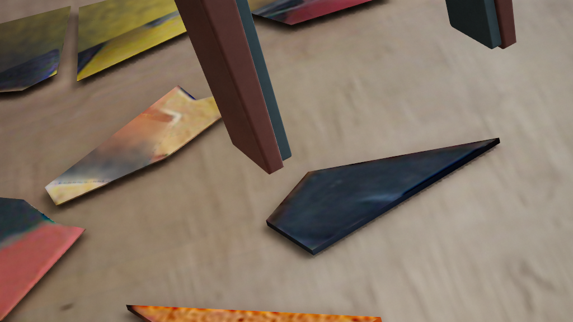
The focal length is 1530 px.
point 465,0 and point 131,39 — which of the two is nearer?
point 465,0

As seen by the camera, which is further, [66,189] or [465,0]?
[66,189]

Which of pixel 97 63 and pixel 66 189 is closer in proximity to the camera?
pixel 66 189

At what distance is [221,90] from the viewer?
0.37 meters

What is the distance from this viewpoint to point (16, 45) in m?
0.54

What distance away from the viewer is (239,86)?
36.2cm

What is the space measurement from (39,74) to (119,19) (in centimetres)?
3.8

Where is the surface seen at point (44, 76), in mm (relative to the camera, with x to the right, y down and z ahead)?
(-81, -28, 511)

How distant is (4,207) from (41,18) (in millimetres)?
116

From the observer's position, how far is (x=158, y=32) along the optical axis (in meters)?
0.52

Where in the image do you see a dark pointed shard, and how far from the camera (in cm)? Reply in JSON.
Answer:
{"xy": [353, 195], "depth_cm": 41.5}

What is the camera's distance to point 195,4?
353 millimetres

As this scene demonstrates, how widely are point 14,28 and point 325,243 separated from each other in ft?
0.63

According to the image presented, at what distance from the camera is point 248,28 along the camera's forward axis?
35.7 cm

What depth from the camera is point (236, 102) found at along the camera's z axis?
368 millimetres

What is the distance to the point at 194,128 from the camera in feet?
1.52

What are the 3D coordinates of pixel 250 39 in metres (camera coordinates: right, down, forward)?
(-0.008, -0.029, 0.359)

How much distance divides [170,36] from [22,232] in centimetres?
10.4
